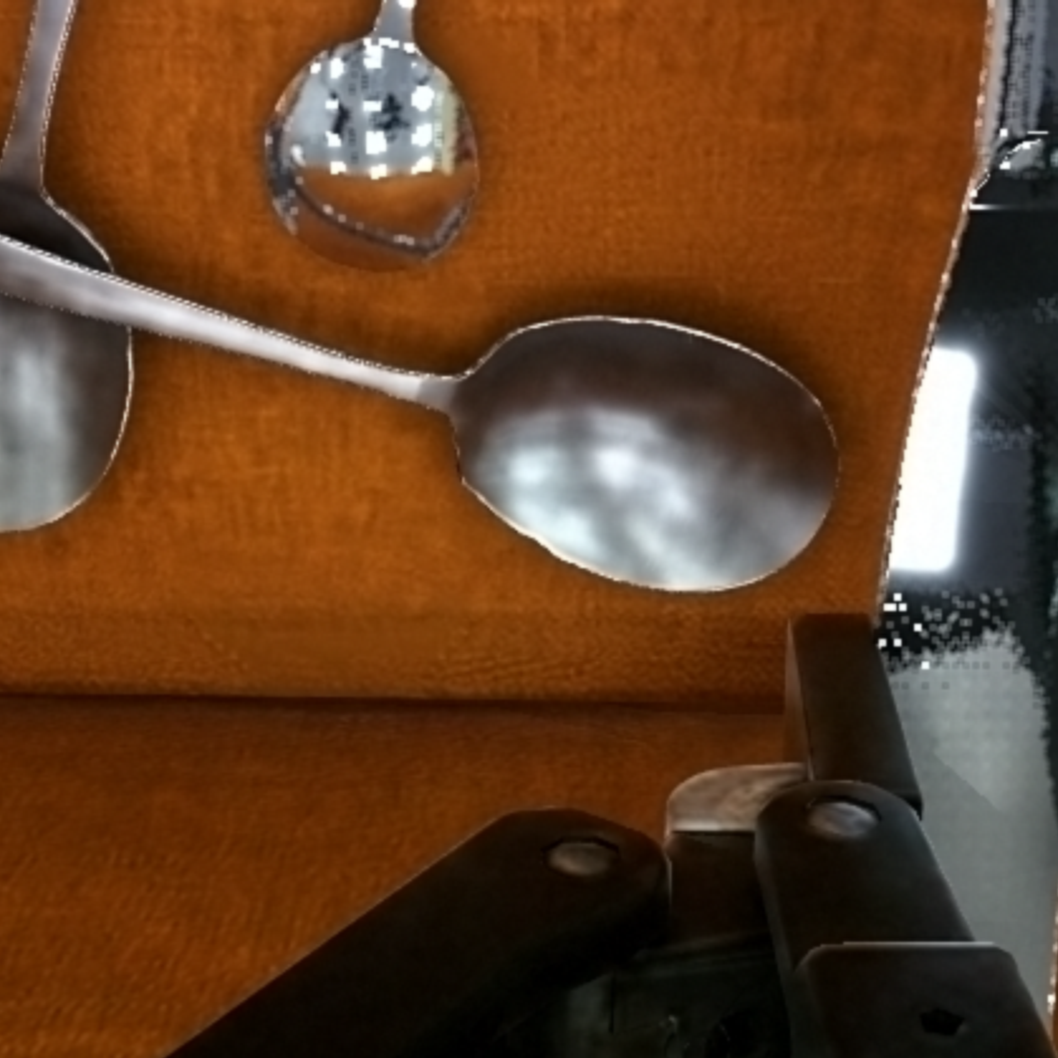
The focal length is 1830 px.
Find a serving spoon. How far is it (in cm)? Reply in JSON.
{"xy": [647, 435], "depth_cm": 38.6}
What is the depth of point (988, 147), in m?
0.14
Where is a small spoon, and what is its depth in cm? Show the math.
Position in the image: (405, 195)
Endpoints: (321, 53), (419, 264)
Size in pixels = sqrt((419 - 321)^2 + (264 - 53)^2) = 233 px
Real size: about 4.5 cm
Depth = focal length * real size / size in pixels = 1830 * 4.5 / 233 = 35.3 cm
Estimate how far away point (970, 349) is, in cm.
14.9
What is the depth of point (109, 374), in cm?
37.0
